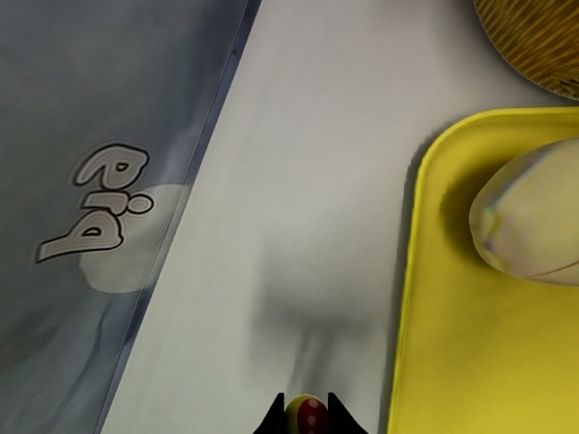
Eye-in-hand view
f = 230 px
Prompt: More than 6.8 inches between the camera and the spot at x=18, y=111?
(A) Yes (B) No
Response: B

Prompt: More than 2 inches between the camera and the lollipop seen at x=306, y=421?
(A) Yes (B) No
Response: A

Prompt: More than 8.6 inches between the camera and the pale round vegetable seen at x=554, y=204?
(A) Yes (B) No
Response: B

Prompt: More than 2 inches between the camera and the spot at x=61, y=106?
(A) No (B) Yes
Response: B

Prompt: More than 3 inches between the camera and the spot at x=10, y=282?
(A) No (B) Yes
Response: B

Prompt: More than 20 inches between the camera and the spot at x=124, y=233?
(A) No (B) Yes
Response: A

